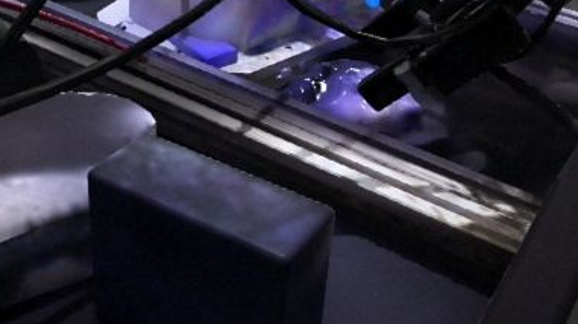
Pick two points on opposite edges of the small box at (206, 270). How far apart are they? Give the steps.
True span ≈ 10.6 cm
Edges: (89, 223), (322, 318)
Span in the image = √((322 − 89)² + (318 − 223)²) = 252 px
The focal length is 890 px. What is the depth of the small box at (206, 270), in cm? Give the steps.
Distance = focal length × true span / span in the image = 890 × 10.6 / 252 = 37.4 cm
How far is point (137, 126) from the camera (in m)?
0.490
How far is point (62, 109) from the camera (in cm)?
50.0
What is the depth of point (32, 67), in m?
0.536
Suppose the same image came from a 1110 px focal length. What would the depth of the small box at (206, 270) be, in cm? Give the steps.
Distance = focal length × true span / span in the image = 1110 × 10.6 / 252 = 46.7 cm
